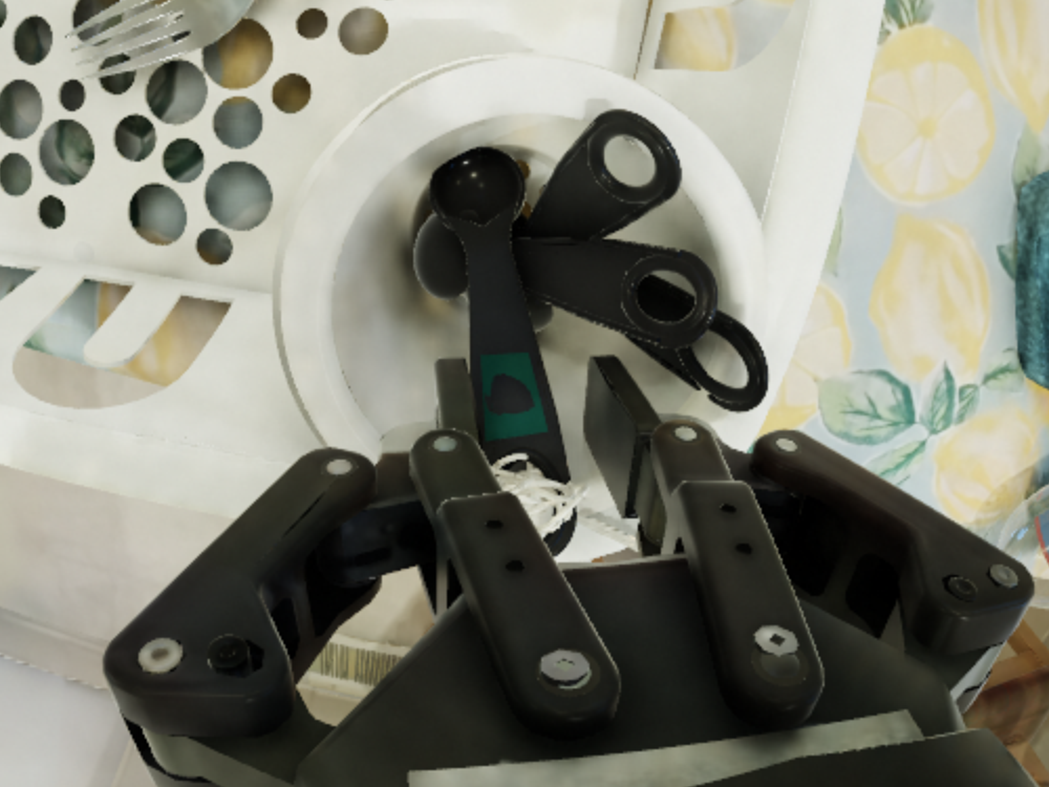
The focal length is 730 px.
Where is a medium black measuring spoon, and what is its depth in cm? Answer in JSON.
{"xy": [569, 284], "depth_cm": 19.1}
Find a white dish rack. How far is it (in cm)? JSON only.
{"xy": [351, 332], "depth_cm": 18.7}
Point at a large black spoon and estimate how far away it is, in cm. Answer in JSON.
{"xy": [582, 187], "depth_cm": 17.1}
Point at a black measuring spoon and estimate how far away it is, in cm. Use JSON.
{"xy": [750, 345], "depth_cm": 15.4}
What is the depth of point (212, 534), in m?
1.216
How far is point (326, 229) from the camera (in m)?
0.161
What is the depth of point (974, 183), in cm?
24.5
